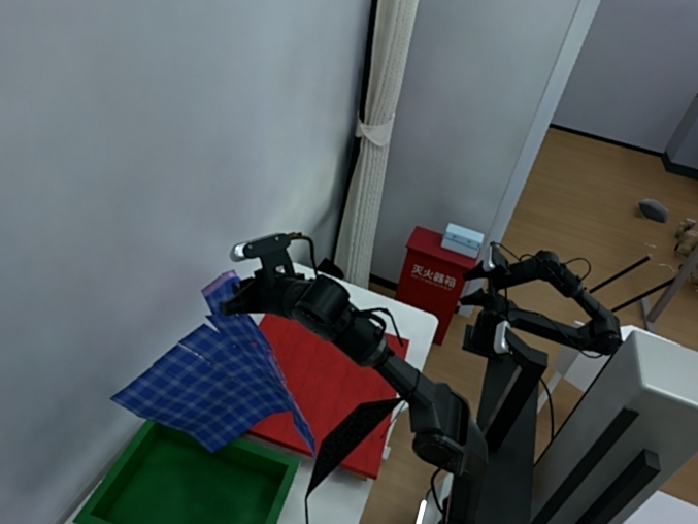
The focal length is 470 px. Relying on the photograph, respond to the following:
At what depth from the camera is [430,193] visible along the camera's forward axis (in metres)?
2.472

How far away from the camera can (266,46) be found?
1138 mm

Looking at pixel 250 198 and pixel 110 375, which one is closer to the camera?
pixel 110 375

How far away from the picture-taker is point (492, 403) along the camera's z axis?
1244 mm

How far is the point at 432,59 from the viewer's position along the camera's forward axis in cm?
209.7

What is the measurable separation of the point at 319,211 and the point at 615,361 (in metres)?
1.304

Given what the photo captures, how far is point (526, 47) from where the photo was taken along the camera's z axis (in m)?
1.936

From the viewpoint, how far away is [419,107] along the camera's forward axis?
2.243 metres

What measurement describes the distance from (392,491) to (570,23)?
79.01 inches

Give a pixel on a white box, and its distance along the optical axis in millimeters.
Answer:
(455, 232), 2274 millimeters

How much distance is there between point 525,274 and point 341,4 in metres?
1.014

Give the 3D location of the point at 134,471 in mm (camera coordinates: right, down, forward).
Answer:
(-497, 482, 1127)

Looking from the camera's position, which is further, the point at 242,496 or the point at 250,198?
the point at 250,198

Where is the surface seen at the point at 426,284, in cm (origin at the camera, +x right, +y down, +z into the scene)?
(39.4, 10.4, 241.6)

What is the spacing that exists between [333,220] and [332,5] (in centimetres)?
103.6

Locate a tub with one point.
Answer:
(145, 500)

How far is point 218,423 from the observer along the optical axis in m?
1.106

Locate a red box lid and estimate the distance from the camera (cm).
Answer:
(420, 243), 233.5 cm

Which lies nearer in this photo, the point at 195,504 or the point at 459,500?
the point at 459,500

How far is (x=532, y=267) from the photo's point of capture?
1.171 meters
